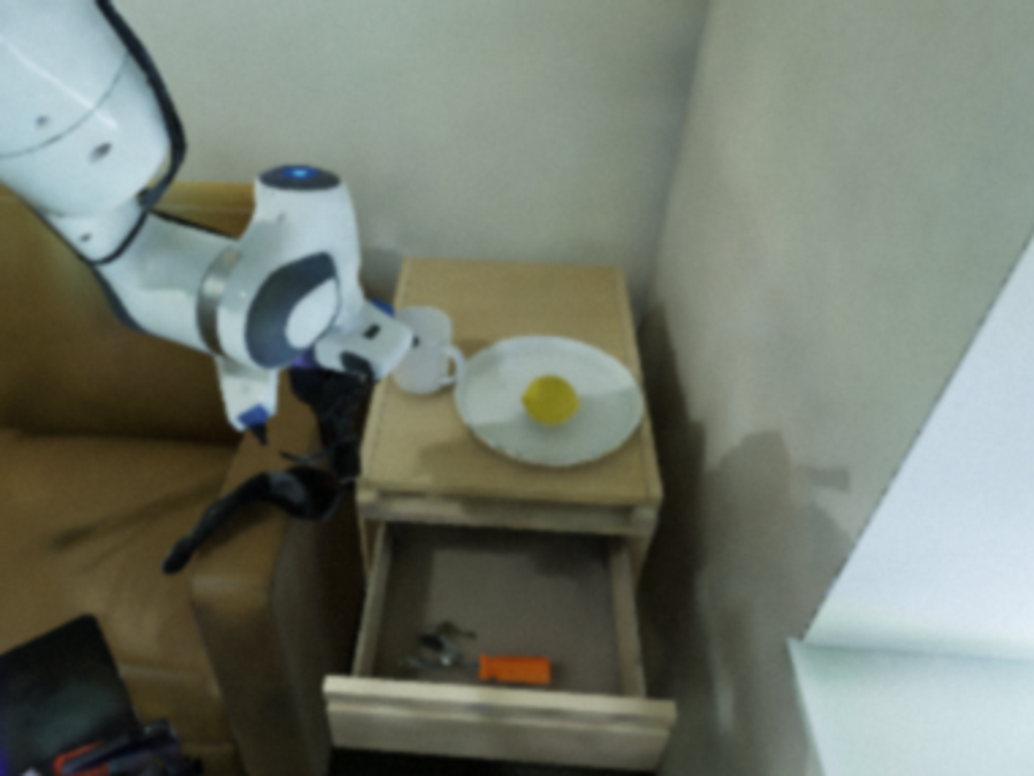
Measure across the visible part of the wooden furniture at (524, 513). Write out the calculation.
Physical size ≈ 38.3 cm
Endpoints: (355, 502), (656, 522)
Apparent size = √((656 - 355)² + (522 - 502)²) = 302 px
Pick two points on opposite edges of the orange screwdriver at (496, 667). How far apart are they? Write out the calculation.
Physical size ≈ 18.9 cm
Endpoints: (399, 664), (550, 670)
Apparent size = √((550 - 399)² + (670 - 664)²) = 151 px
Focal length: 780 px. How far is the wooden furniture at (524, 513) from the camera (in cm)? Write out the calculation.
Distance from the camera = focal length × physical size / apparent size = 780 × 38.3 / 302 = 98.9 cm
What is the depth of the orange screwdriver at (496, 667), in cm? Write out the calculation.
Distance from the camera = focal length × physical size / apparent size = 780 × 18.9 / 151 = 97.6 cm
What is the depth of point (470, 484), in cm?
99.7
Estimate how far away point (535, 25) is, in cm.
131.4
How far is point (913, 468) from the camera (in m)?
0.612
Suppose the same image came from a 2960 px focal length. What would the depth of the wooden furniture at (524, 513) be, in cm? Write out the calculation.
Distance from the camera = focal length × physical size / apparent size = 2960 × 38.3 / 302 = 375.4 cm
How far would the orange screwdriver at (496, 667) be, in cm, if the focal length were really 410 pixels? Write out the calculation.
Distance from the camera = focal length × physical size / apparent size = 410 × 18.9 / 151 = 51.3 cm
